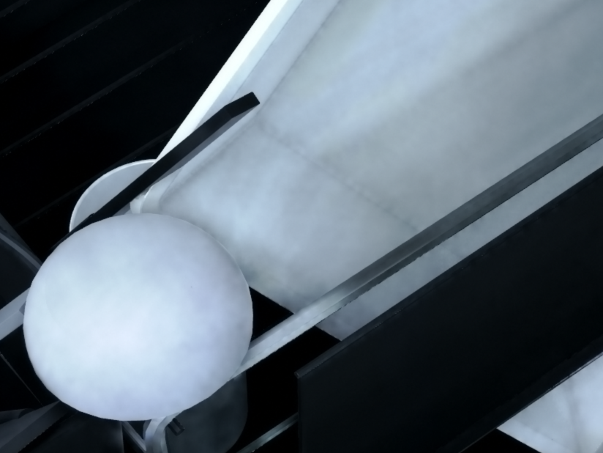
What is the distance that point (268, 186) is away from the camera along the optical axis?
24.20 inches

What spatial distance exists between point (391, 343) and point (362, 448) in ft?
0.122

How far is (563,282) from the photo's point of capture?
63.2 centimetres

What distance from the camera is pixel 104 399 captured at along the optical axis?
1.809 feet

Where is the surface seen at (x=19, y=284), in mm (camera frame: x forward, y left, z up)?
(605, 63, -13)

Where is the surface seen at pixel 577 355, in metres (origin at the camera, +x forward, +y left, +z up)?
(0.665, -0.068, -0.032)

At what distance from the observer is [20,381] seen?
64.7 centimetres

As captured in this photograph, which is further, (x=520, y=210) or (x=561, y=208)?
(x=520, y=210)

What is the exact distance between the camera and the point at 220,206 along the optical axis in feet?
1.967

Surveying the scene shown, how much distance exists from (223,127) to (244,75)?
2.2cm

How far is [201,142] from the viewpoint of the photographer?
22.11 inches

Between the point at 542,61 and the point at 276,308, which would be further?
the point at 276,308

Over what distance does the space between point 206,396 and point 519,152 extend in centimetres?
14.4

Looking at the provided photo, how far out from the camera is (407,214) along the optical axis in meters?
0.656

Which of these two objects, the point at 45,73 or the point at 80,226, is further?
the point at 45,73

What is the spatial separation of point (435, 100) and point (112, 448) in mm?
121

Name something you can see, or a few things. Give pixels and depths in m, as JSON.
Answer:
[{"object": "black utensil", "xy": [179, 160], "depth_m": 0.567}]

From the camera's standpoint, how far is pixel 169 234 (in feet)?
1.837
